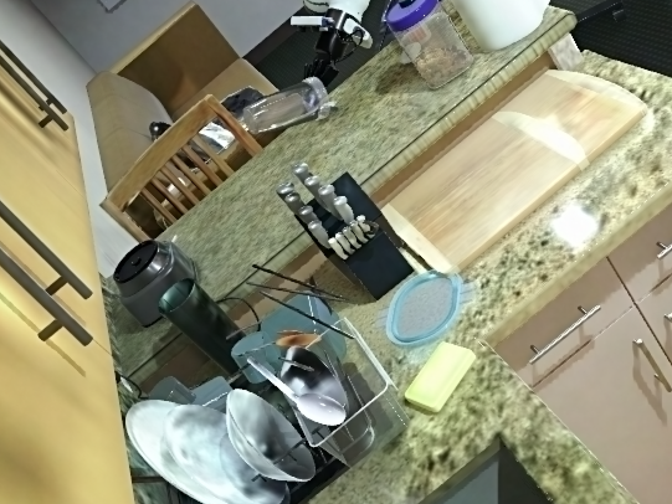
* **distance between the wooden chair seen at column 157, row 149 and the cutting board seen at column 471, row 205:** 1.17 m
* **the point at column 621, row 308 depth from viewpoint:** 1.47 m
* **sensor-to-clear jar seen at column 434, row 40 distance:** 1.71 m
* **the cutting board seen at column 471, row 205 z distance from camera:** 1.58 m
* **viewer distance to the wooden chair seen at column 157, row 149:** 2.42 m
